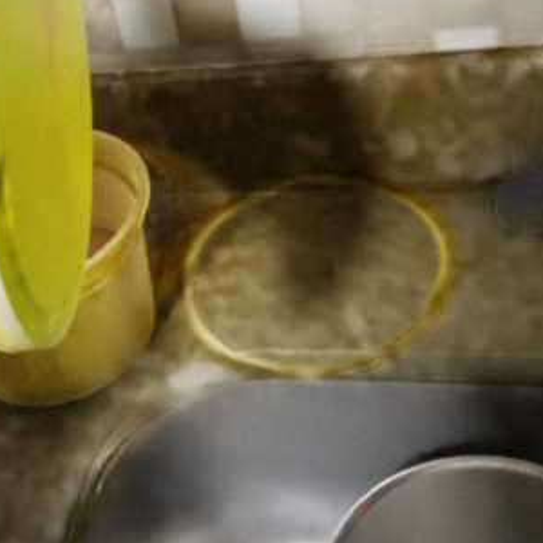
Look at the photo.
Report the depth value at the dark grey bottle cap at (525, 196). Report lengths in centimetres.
41.7 centimetres
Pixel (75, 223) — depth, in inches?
8.7 inches
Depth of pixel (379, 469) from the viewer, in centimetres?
42.2 centimetres
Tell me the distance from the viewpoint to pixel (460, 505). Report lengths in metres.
0.377 metres
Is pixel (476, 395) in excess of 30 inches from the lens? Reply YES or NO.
NO
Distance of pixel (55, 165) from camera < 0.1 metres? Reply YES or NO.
NO
